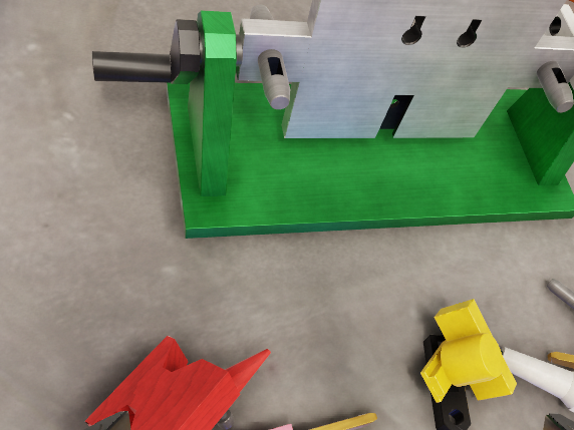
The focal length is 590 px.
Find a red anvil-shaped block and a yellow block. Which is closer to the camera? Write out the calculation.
Red anvil-shaped block: pixel (178, 391), depth ≈ 25.4 cm
Yellow block: pixel (462, 332), depth ≈ 30.0 cm
Depths: 25.4 < 30.0
Closer: red anvil-shaped block
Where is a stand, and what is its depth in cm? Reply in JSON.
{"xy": [418, 104], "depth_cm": 33.1}
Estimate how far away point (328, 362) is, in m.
0.309
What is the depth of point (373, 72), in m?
0.302
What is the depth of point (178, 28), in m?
0.260
